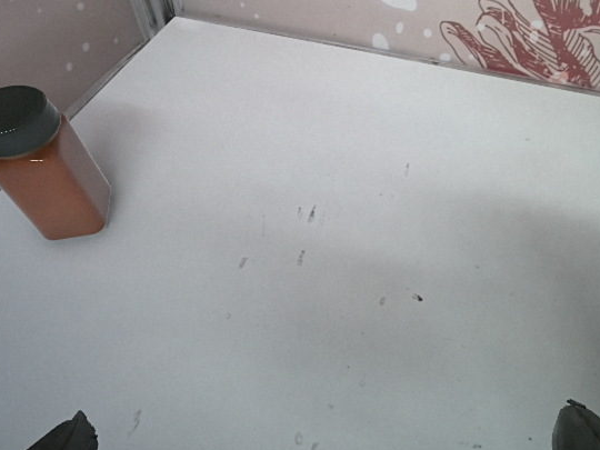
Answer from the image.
Which way to the reddish-brown spice jar at pixel (61, 192) from the tool tip, left or right?
[1] right
[2] left
[2] left
How much does the wrist need to advance for the fingertips to be even with the surface at (9, 357)?
[1] 14.7 centimetres
[2] 29.9 centimetres
[1] 14.7 centimetres
left or right of the gripper, the surface at (9, 357)?
[1] right
[2] left
[2] left
Does aligning the hand with the surface at (233, 249) involve moving right?
[1] No
[2] Yes
[1] No
How far away does the reddish-brown spice jar at pixel (61, 192) sit from the point where this was shot?
[1] 50.8 centimetres
[2] 15.4 centimetres
[3] 8.5 centimetres
[4] 28.0 centimetres
[4] 28.0 centimetres
